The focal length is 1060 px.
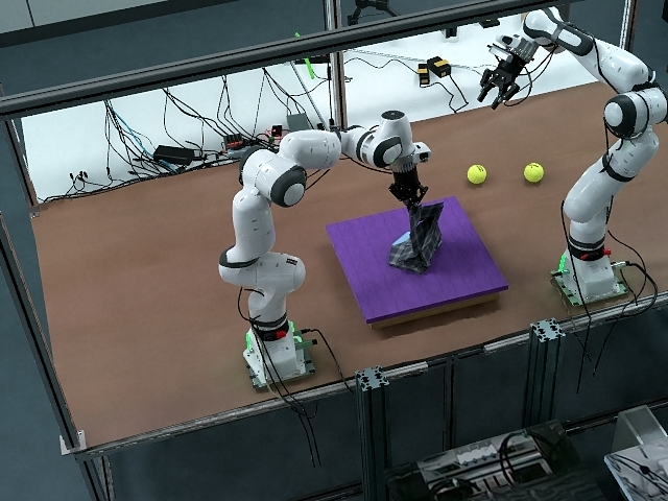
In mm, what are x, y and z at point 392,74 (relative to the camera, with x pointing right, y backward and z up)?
(250, -4487, 745)

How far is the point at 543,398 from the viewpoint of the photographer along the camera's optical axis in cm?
333.3

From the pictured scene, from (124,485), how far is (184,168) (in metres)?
1.210

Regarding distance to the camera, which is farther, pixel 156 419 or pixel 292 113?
pixel 292 113

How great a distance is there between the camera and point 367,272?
3.460 m

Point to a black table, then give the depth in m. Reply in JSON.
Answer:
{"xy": [494, 469], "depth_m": 3.183}

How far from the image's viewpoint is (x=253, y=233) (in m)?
2.906

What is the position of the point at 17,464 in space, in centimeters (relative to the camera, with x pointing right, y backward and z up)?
(-119.8, -400.4, -81.1)

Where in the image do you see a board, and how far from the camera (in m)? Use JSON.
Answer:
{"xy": [368, 267], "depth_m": 3.479}

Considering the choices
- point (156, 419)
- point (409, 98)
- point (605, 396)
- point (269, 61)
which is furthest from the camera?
point (409, 98)

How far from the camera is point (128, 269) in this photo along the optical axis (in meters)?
3.652

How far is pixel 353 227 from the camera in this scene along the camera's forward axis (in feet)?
11.933

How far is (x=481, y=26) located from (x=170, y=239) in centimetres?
184.8

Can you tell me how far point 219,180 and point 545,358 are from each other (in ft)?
4.771

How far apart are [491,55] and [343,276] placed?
149.7 cm

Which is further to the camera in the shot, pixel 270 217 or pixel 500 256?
pixel 500 256

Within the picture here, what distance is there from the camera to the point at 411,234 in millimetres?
3384

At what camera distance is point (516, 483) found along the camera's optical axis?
3.139 meters

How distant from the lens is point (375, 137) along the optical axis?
10.176 feet
